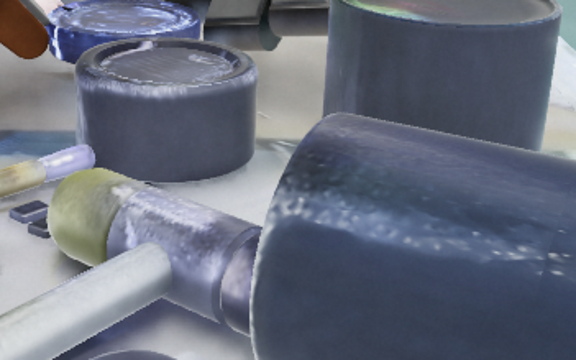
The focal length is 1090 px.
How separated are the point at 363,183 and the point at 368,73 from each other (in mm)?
76

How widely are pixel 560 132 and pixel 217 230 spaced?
20.8cm

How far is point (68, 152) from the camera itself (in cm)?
36.1

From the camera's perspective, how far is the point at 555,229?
8.10 inches

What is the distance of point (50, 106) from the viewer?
432mm

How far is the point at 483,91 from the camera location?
285mm

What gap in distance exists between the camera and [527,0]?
316 millimetres

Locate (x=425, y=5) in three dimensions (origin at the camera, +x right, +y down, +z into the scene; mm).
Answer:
(39, -49, 308)

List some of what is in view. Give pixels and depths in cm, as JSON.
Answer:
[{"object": "short dark cylinder", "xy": [155, 99], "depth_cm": 35.1}, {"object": "hammer", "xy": [212, 280], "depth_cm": 26.7}]

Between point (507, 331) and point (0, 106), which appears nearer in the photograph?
point (507, 331)

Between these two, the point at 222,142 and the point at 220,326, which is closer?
the point at 220,326

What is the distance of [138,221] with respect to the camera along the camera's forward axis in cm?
28.2

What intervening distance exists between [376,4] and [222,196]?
3.49 inches

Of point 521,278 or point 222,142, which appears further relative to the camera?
point 222,142

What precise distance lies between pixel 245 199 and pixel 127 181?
0.067 m

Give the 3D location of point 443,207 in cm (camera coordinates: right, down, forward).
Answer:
(3.1, 0.5, 21.4)

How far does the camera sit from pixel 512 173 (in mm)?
218

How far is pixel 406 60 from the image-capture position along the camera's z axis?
0.284 m
